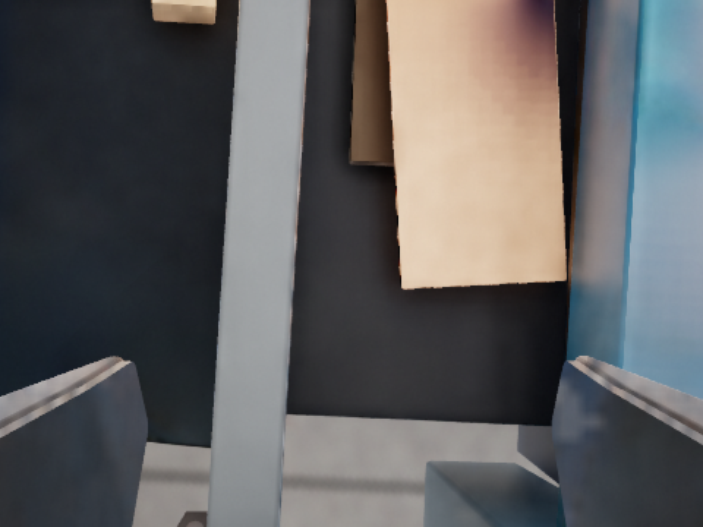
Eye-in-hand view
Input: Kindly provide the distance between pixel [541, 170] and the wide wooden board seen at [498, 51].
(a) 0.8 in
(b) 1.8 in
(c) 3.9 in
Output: b
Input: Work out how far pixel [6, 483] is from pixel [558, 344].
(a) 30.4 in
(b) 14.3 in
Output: b
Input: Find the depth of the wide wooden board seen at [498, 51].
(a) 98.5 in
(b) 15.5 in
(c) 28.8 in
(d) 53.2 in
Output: b
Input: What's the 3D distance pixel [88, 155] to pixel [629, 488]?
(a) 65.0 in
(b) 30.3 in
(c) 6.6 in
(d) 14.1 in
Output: d
